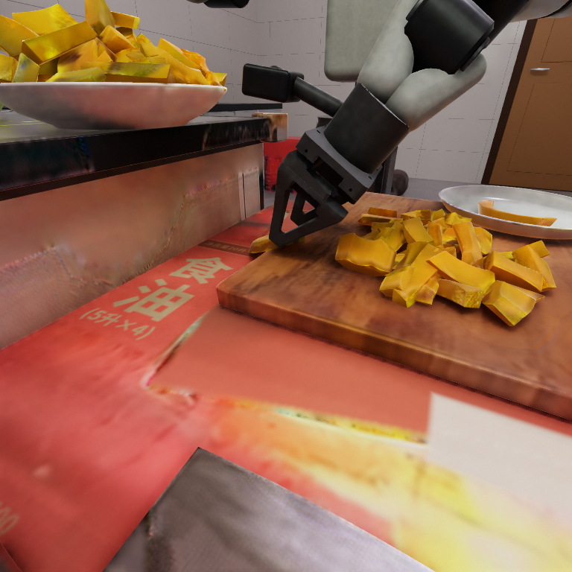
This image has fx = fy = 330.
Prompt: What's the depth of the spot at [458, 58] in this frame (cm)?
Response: 23.7

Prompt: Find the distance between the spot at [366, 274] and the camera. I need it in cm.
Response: 30.5

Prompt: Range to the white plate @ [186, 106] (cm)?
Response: 27.9

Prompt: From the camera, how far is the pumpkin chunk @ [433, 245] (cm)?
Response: 29.5

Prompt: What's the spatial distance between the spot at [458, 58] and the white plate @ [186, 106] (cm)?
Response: 21.1

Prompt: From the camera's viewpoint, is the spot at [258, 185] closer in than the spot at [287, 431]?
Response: no

